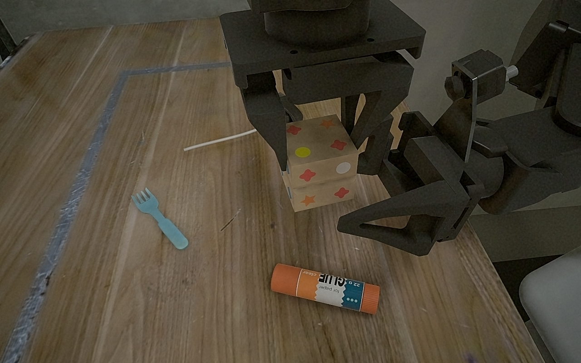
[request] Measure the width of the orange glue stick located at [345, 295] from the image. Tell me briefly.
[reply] Something like 26 millimetres.
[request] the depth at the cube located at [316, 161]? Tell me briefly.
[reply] 242 millimetres or so.
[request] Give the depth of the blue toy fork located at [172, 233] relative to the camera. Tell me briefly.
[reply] Looks like 415 millimetres.
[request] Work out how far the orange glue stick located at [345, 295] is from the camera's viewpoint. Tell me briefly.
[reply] Roughly 333 millimetres.
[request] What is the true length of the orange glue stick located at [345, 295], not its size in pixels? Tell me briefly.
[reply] around 75 millimetres
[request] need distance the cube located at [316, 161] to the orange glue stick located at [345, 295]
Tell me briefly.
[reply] They're about 152 millimetres apart.
